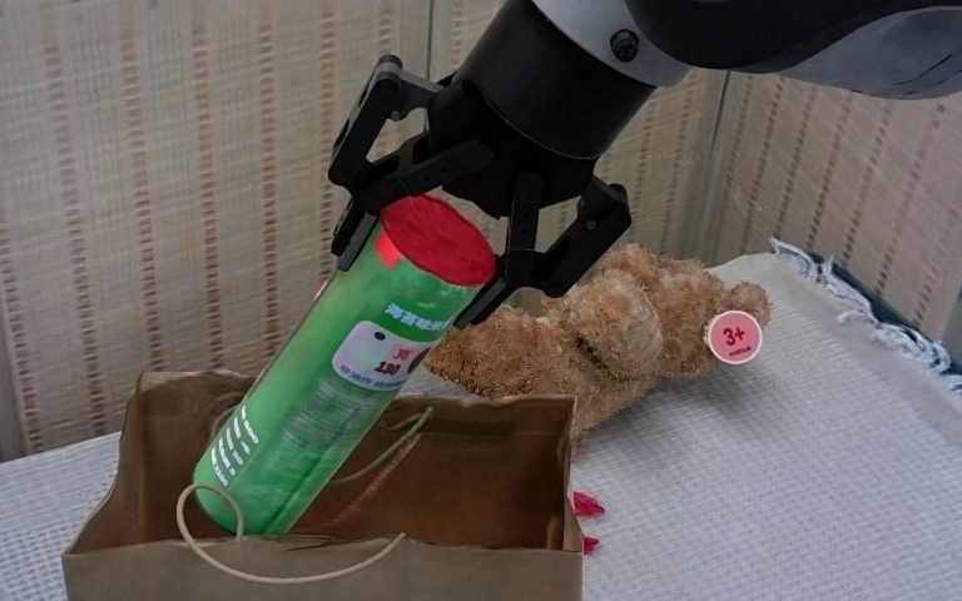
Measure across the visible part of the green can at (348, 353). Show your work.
Actual span ≈ 19.4 cm
Edge pixels: (233, 498), (460, 214)
Apparent span = sqrt((460 - 233)^2 + (498 - 214)^2) = 364 px
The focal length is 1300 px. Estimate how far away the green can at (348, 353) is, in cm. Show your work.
Distance from the camera = focal length * actual span / apparent span = 1300 * 19.4 / 364 = 69.3 cm
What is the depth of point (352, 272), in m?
0.617
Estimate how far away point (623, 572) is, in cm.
105.6
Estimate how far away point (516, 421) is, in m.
0.802
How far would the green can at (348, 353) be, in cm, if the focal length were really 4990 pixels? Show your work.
Distance from the camera = focal length * actual span / apparent span = 4990 * 19.4 / 364 = 266.0 cm
